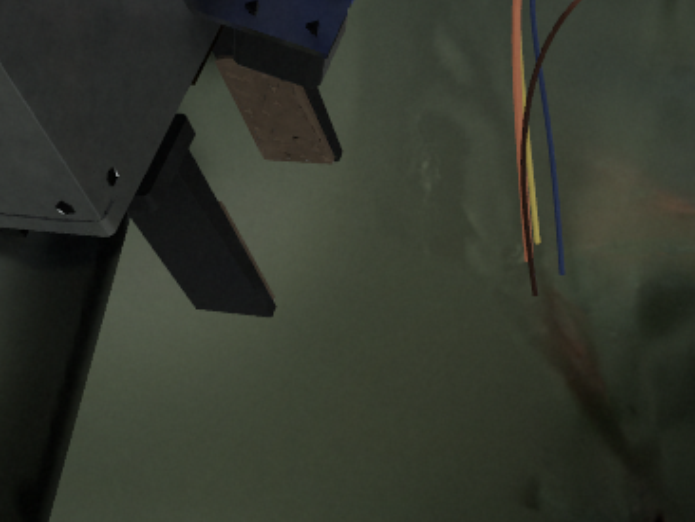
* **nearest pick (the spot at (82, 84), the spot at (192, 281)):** The spot at (82, 84).
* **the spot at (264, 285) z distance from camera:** 45.5 cm.
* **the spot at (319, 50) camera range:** 38.6 cm.
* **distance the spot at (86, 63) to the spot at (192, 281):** 11.7 cm.
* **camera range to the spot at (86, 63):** 35.3 cm.
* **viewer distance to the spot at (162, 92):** 38.2 cm.
